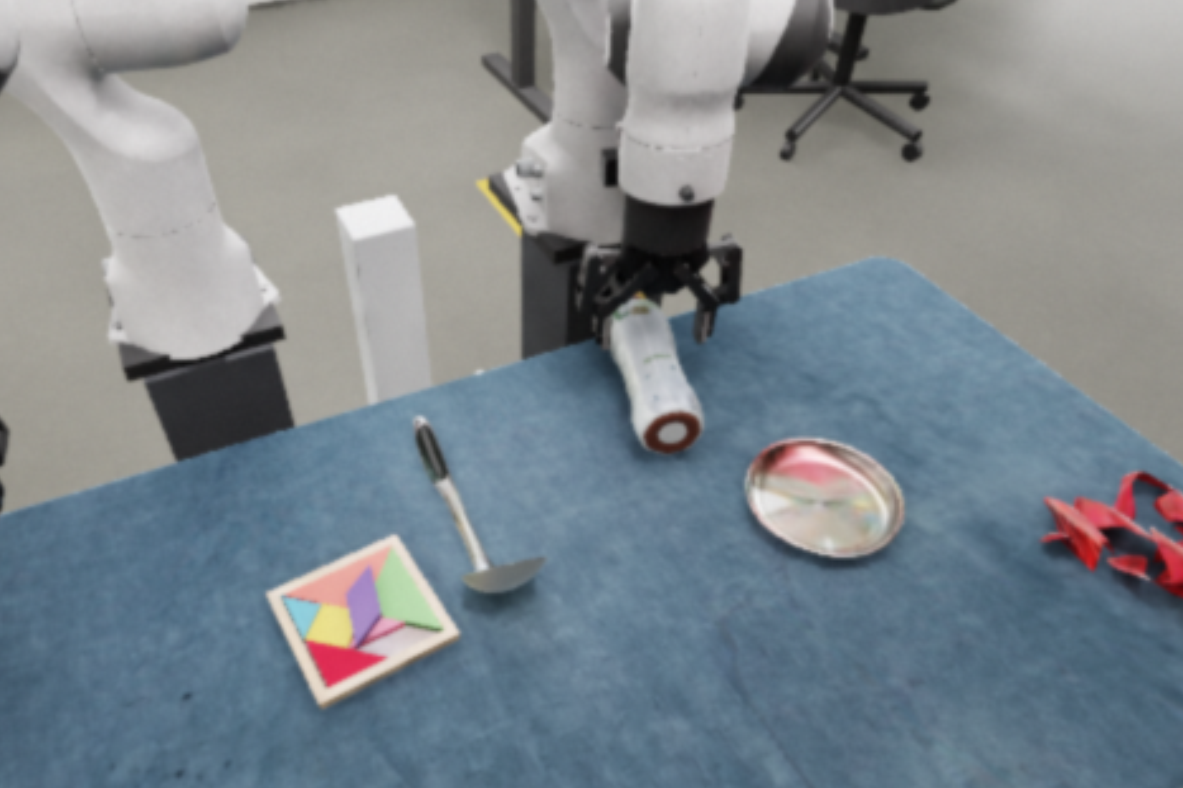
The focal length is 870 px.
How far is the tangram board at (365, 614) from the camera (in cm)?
68.3
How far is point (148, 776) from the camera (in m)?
0.61
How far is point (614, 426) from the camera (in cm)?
84.3
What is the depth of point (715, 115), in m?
0.66
